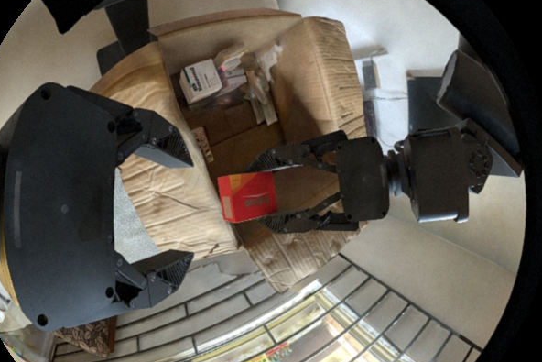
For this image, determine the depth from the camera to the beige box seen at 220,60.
319 millimetres

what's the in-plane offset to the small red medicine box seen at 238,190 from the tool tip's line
45 millimetres right, 22 millimetres up

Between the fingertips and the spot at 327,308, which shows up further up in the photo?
the fingertips

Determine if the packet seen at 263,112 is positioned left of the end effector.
no

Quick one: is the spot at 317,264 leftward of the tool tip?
no

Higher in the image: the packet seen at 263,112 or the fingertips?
the packet seen at 263,112

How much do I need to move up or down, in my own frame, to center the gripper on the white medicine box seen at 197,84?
235 millimetres up

